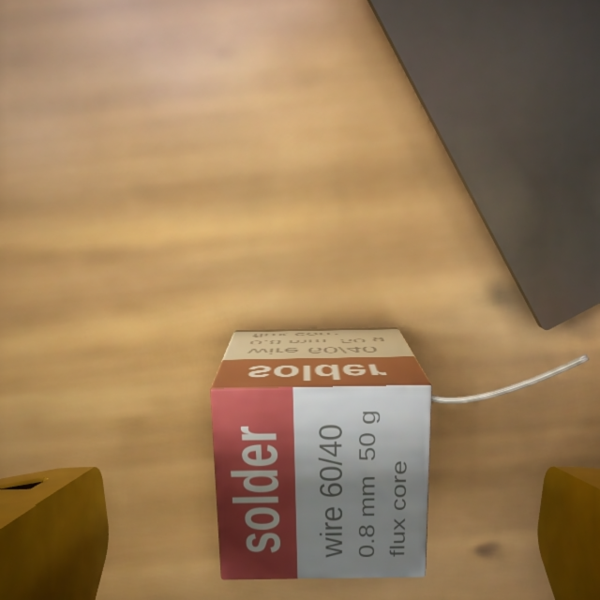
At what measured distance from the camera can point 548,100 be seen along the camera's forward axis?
0.11 m

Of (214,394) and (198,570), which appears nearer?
(214,394)

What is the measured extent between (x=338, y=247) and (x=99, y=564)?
7.2 centimetres

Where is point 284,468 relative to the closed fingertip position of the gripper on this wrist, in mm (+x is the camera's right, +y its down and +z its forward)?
(-6, -2, 8)

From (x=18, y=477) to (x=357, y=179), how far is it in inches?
3.14

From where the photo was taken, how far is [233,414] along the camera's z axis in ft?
0.30

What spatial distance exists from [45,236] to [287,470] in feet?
0.23

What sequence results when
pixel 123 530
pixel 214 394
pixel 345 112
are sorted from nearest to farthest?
pixel 214 394 < pixel 345 112 < pixel 123 530

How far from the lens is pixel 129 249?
12.0 cm

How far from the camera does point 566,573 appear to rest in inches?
3.07

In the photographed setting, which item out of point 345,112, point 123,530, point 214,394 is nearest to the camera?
point 214,394

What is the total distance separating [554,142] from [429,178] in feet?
0.08

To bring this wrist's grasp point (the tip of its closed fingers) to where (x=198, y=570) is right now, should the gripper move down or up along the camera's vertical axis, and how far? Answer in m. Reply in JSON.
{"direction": "down", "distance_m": 0.036}

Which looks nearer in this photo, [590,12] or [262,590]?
[590,12]

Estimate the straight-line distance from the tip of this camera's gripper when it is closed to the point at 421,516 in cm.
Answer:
2.0

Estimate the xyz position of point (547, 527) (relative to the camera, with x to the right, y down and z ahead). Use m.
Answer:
(0.036, 0.033, 0.085)

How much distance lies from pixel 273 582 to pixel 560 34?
133 mm

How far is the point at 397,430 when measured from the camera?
9.2cm

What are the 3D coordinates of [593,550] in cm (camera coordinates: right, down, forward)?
(3.6, 3.1, 7.1)

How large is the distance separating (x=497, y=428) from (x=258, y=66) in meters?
0.09

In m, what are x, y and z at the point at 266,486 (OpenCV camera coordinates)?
(-0.005, 0.030, 0.094)

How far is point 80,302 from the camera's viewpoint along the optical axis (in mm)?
123

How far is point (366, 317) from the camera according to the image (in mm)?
123

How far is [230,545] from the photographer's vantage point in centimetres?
9.7

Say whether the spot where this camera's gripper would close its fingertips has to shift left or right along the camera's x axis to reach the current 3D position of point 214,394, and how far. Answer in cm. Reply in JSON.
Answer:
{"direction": "left", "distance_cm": 1.7}

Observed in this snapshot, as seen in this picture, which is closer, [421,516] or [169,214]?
[421,516]

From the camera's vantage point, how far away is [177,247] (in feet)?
0.39
